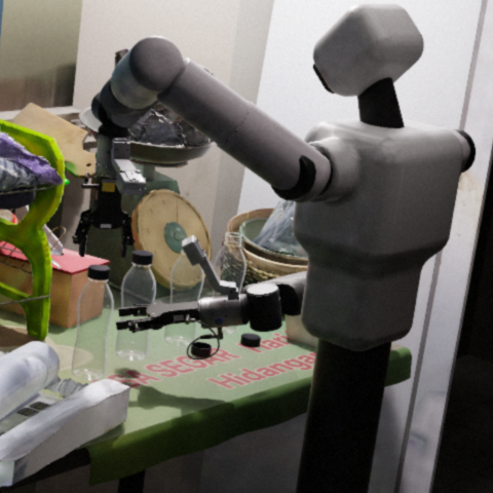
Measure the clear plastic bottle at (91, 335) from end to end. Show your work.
Actual size ≈ 18.7 cm
Edge pixels: (88, 379), (97, 280)
Size in pixels = √((97 − 88)² + (379 − 280)²) = 99 px
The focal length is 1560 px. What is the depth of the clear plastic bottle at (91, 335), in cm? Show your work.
Depth = focal length × actual size / size in pixels = 1560 × 18.7 / 99 = 294.7 cm
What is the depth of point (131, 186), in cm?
265.0
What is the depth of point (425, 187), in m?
2.627
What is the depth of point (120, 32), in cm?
360.9
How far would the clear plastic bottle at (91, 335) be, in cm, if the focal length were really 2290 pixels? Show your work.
Depth = focal length × actual size / size in pixels = 2290 × 18.7 / 99 = 432.6 cm
